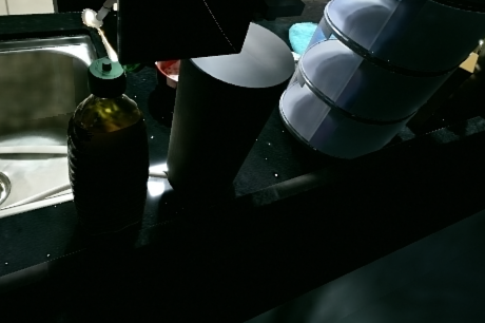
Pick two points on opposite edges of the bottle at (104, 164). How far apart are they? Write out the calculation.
Physical size ≈ 8.8 cm
Opposite edges: (67, 164), (149, 164)
Size in the image = 149 − 67 = 82 px
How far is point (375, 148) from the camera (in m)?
0.64
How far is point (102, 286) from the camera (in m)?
0.39
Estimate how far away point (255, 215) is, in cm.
48.2
